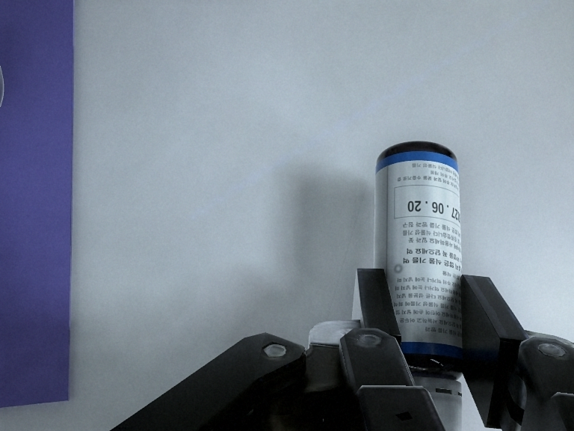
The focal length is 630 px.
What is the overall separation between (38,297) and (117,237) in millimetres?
32

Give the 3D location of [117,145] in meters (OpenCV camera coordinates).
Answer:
(-0.060, -0.025, 0.226)

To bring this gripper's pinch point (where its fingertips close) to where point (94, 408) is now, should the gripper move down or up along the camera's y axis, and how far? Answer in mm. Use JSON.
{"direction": "down", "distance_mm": 35}

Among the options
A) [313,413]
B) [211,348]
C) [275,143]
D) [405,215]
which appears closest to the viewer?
[313,413]

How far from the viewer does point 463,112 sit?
226 millimetres

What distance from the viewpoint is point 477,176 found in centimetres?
21.8

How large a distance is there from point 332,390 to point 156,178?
0.410ft

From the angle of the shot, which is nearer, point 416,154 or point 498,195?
point 416,154

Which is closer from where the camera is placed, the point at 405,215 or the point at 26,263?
the point at 405,215

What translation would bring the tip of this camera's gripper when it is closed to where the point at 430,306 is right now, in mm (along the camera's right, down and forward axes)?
(1, -2, -12)

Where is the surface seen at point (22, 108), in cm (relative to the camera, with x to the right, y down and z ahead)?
(-9.6, -3.9, 22.9)

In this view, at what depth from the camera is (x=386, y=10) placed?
0.240 m

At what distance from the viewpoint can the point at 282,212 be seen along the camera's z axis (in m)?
0.216

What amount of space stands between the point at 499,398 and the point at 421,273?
0.038m

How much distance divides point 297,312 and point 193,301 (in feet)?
0.113

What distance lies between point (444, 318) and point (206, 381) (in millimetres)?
73

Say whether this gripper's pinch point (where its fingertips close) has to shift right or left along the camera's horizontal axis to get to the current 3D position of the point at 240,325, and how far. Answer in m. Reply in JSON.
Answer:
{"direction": "left", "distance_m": 0.050}

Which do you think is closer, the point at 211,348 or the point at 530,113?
the point at 211,348

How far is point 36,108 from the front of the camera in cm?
22.9

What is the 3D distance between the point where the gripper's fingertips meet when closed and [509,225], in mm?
62

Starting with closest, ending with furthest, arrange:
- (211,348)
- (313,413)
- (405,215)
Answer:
(313,413)
(405,215)
(211,348)

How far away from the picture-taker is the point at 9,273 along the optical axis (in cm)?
21.0

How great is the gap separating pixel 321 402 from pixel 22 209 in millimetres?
143

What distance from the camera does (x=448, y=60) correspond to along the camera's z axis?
23.2 cm

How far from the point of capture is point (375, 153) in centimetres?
22.2

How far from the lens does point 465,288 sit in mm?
162

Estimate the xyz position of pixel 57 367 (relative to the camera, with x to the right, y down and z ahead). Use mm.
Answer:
(-73, 48, 201)
